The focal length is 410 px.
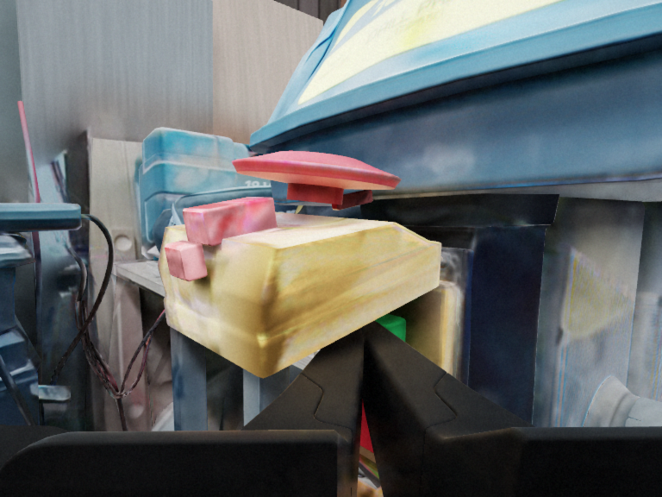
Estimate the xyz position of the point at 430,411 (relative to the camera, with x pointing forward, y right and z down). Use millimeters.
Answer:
(60, 15, 24)

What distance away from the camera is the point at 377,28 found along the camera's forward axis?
0.136m

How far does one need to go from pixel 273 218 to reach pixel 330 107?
5.3cm

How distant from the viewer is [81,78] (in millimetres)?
846

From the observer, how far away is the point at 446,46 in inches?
4.26

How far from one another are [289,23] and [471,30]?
1.347 m

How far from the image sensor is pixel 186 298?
0.091 m

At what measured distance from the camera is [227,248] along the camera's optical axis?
79 millimetres

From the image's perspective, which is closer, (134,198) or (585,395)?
(585,395)

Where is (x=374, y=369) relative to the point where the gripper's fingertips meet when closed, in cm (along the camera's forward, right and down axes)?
(-2.5, 0.2, 0.0)

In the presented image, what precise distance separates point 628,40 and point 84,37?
3.373ft

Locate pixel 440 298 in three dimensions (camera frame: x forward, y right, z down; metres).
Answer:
(0.112, 0.030, 0.014)

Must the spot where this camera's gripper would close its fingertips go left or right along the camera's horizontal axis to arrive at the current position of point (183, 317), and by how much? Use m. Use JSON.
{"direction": "left", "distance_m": 0.041}

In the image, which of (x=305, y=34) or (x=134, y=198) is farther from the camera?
(x=305, y=34)

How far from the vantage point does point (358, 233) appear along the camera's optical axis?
8.2 centimetres

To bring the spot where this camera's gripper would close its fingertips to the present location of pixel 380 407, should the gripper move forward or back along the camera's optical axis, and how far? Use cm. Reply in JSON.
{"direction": "back", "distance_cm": 2.8}

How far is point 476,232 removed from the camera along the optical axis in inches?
4.51

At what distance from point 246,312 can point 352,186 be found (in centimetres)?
4.0

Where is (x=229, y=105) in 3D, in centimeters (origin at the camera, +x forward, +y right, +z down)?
(113.4, -28.0, -39.4)

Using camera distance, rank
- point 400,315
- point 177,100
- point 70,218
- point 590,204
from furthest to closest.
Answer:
point 177,100, point 70,218, point 590,204, point 400,315

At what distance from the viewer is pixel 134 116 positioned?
93.4 cm

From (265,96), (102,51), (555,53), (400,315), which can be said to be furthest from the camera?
(265,96)

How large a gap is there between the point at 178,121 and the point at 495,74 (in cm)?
104.9

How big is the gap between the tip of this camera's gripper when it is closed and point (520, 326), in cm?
5.9

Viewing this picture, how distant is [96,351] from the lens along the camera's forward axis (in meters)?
0.727

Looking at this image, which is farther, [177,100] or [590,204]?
[177,100]
